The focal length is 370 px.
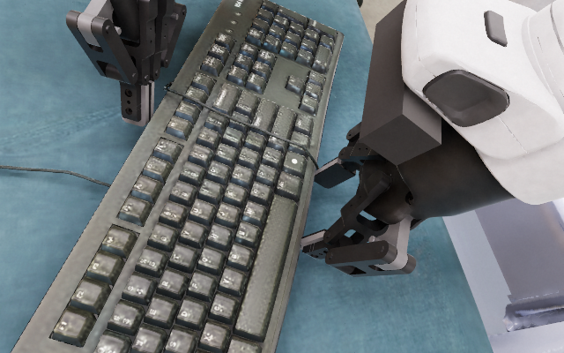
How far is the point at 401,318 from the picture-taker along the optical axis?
343mm

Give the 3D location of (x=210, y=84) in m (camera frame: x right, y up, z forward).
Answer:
(-0.067, 0.086, 0.342)

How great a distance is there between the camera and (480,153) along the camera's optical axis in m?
0.172

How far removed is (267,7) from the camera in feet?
1.376

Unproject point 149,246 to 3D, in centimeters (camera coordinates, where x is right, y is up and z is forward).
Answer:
(-9.4, -4.9, 25.8)

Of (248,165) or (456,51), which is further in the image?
(248,165)

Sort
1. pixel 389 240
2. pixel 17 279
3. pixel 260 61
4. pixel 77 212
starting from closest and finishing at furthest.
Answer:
pixel 389 240, pixel 17 279, pixel 77 212, pixel 260 61

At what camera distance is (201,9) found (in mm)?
449

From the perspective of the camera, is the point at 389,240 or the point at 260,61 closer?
the point at 389,240

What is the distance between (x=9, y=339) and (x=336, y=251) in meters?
0.231

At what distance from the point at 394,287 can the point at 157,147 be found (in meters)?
0.254

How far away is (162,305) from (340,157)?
0.587 feet

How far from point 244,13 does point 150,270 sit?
298 mm

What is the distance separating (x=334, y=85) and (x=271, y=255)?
26.3 centimetres

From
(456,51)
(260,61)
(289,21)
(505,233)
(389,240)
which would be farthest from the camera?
(505,233)

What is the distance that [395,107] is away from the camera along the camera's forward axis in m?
0.157

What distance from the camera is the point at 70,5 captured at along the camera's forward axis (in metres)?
0.392

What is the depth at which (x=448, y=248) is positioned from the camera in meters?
0.397

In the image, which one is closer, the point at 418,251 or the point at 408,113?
the point at 408,113

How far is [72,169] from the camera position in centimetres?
31.4

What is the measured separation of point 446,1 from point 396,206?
11.7 centimetres

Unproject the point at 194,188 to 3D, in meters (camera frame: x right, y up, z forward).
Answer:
(-0.068, -0.009, 0.284)

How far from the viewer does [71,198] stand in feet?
0.995
